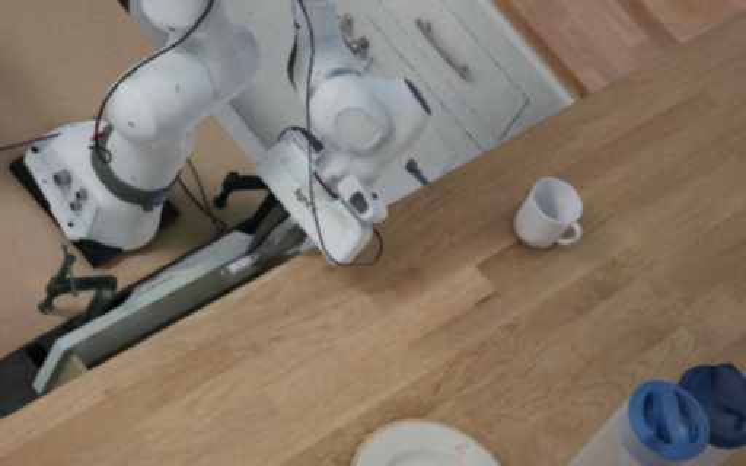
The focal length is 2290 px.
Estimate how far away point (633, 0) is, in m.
3.921
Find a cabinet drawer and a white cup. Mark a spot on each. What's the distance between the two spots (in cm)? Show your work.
Cabinet drawer: at (456, 63), depth: about 390.6 cm
White cup: at (550, 211), depth: about 353.6 cm
Difference across the image: about 28.8 cm
Depth difference = 390.6 - 353.6 = 37.0 cm
Straight-line distance = sqrt(difference across the image^2 + depth difference^2) = sqrt(28.8^2 + 37.0^2) = 46.9 cm
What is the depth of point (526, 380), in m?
3.359
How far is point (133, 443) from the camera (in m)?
3.038
